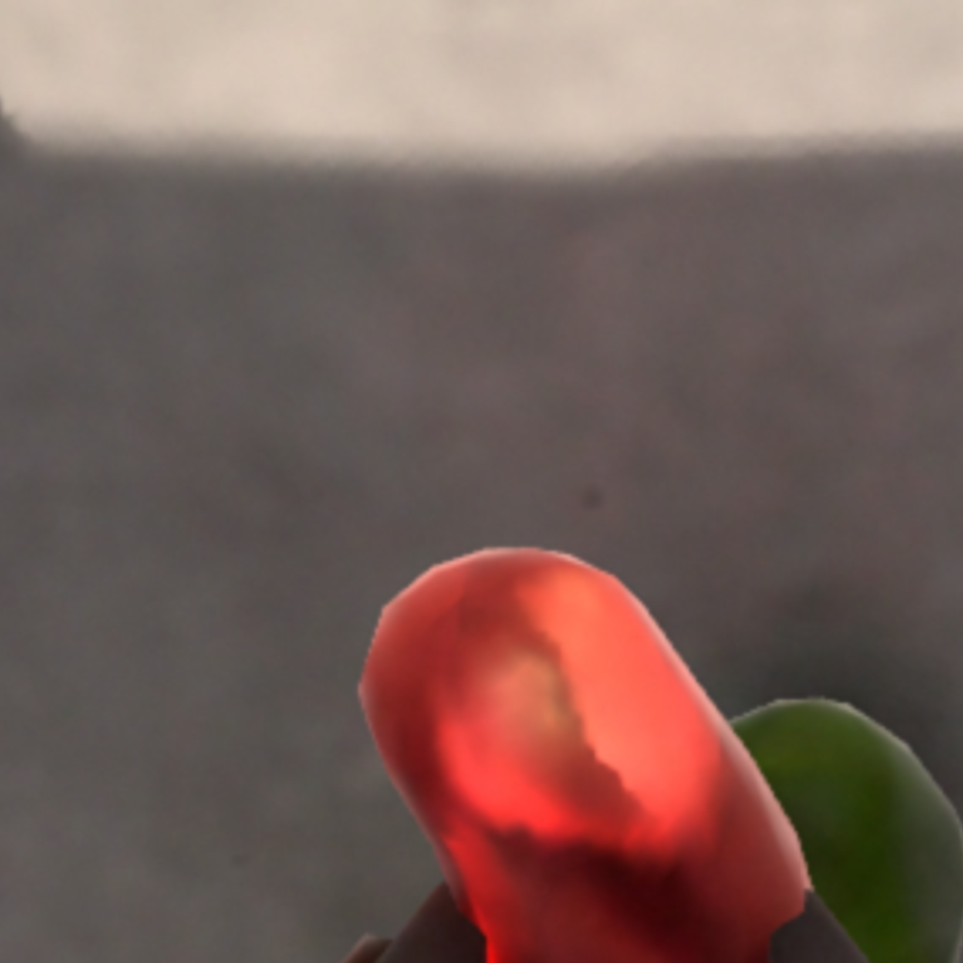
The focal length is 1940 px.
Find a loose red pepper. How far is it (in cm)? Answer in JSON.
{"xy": [542, 761], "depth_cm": 9.0}
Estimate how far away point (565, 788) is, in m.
0.09
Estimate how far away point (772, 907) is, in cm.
10.2
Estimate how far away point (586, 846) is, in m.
0.09
